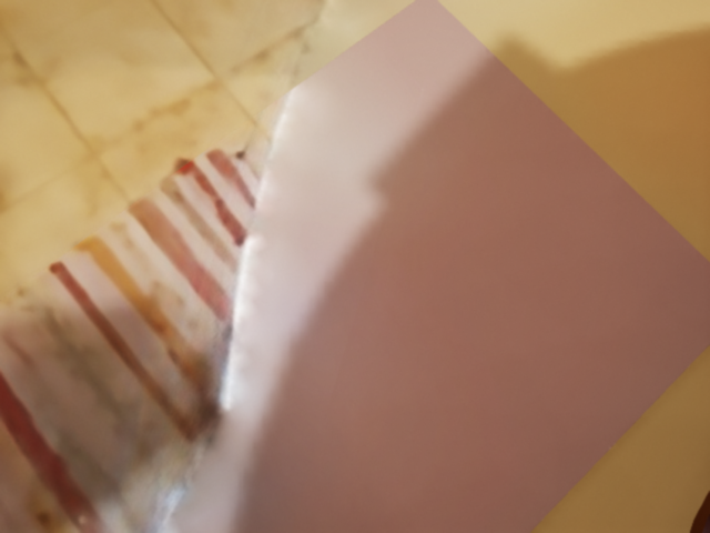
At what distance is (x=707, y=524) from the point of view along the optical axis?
0.84m

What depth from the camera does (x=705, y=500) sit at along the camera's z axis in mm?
875

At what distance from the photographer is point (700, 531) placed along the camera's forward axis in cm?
84.1
